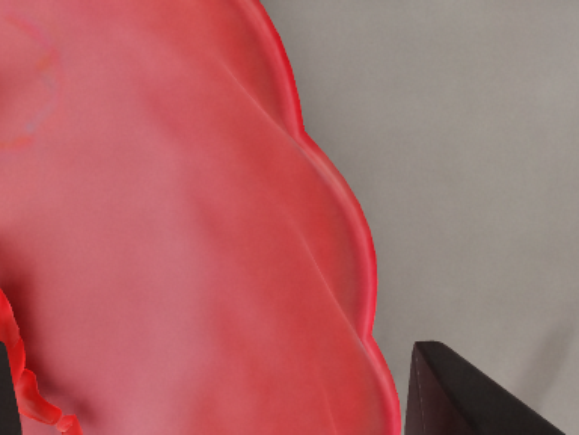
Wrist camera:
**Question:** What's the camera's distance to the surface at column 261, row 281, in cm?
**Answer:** 15.9 cm

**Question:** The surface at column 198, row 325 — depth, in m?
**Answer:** 0.179 m

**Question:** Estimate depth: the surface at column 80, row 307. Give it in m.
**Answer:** 0.181 m

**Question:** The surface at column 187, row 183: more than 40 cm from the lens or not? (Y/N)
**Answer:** N

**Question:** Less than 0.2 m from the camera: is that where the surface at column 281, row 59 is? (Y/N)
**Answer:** Y

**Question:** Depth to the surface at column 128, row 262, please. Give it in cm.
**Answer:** 17.5 cm

